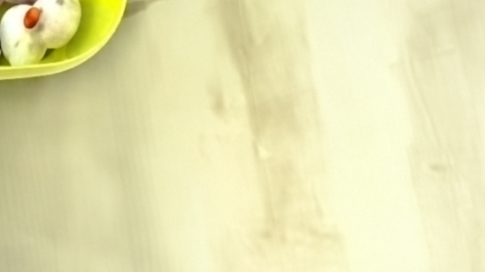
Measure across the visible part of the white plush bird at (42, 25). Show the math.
Actual size ~ 5.2 cm
Edge pixels: (0, 46), (80, 7)
Size in the image = sqrt((80 - 0)**2 + (46 - 7)**2) = 89 px
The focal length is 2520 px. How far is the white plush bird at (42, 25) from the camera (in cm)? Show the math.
Distance = focal length * actual size / size in the image = 2520 * 5.2 / 89 = 147.2 cm
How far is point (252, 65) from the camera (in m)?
1.504
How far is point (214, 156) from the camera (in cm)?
147.7
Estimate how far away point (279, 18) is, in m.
1.518
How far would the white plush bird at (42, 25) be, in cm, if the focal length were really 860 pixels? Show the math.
Distance = focal length * actual size / size in the image = 860 * 5.2 / 89 = 50.2 cm
